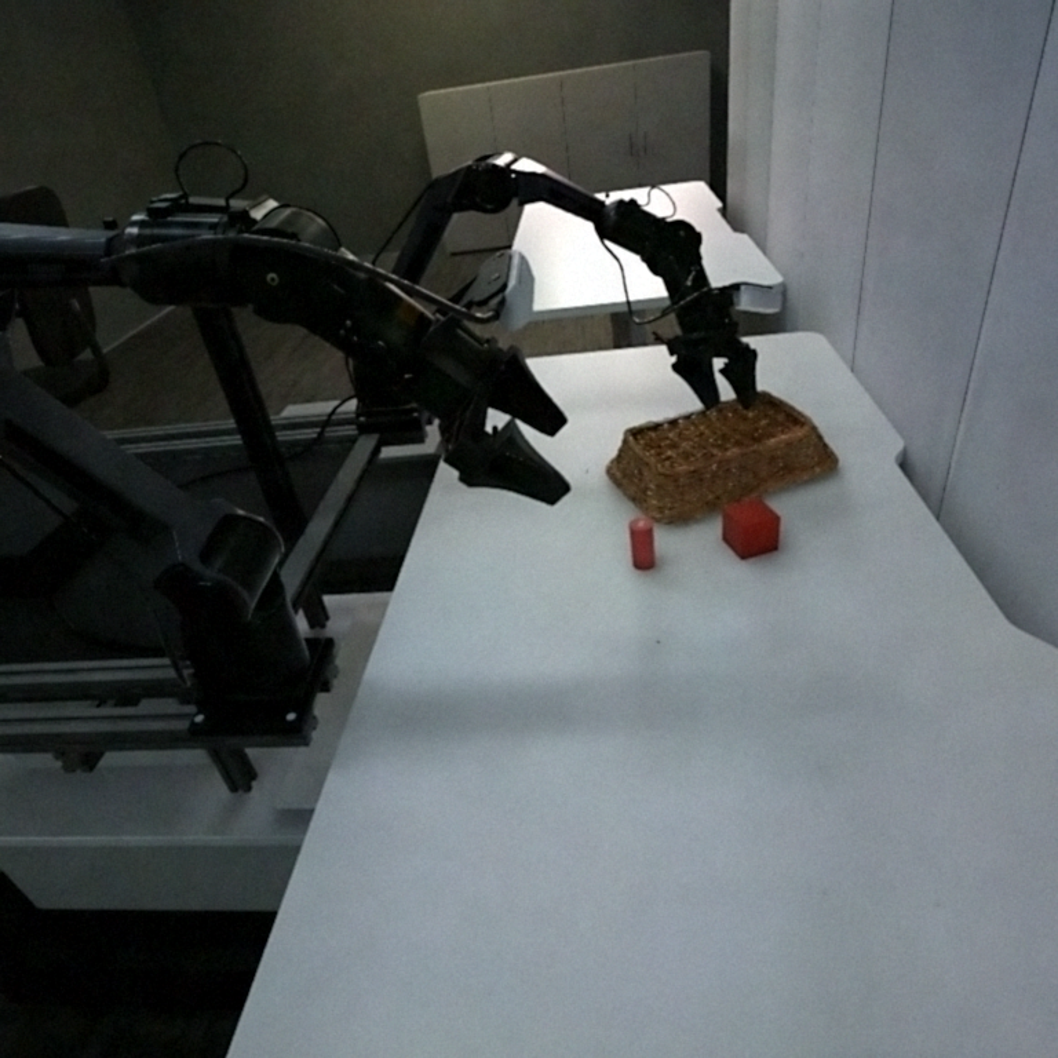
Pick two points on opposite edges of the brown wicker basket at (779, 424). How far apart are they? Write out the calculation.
Physical size ≈ 27.9 cm
Edges: (616, 487), (815, 425)
Apparent size = sqrt((815 - 616)^2 + (487 - 425)^2) = 208 px
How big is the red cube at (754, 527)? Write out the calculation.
Physical size ≈ 7.7 cm
Edges: (721, 536), (781, 520)
Apparent size = sqrt((781 - 721)^2 + (536 - 520)^2) = 62 px
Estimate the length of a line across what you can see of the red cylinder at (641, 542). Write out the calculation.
Physical size ≈ 6.5 cm
Edges: (639, 516), (645, 570)
Apparent size = sqrt((645 - 639)^2 + (570 - 516)^2) = 54 px
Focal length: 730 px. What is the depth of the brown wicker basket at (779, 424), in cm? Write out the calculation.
Depth = focal length * physical size / apparent size = 730 * 27.9 / 208 = 97.9 cm
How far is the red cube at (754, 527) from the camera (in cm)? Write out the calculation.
Depth = focal length * physical size / apparent size = 730 * 7.7 / 62 = 90.7 cm
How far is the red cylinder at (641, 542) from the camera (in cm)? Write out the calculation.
Depth = focal length * physical size / apparent size = 730 * 6.5 / 54 = 87.9 cm
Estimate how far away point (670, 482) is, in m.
0.937
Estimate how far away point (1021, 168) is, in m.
0.714
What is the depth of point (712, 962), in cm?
50.4
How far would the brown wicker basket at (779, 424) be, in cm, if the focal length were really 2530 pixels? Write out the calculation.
Depth = focal length * physical size / apparent size = 2530 * 27.9 / 208 = 339.4 cm
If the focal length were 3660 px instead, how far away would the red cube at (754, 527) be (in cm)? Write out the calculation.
Depth = focal length * physical size / apparent size = 3660 * 7.7 / 62 = 454.5 cm
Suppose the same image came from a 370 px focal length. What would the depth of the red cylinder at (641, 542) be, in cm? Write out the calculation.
Depth = focal length * physical size / apparent size = 370 * 6.5 / 54 = 44.5 cm
